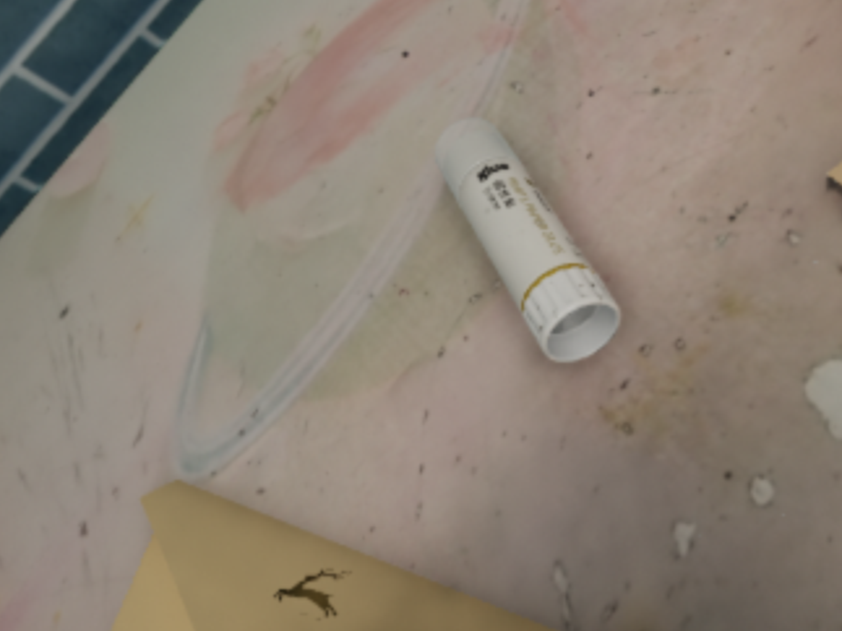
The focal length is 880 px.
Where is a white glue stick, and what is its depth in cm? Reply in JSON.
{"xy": [525, 249], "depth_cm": 26.2}
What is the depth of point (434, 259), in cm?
31.9
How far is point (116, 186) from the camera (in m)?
0.482
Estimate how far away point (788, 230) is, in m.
0.246
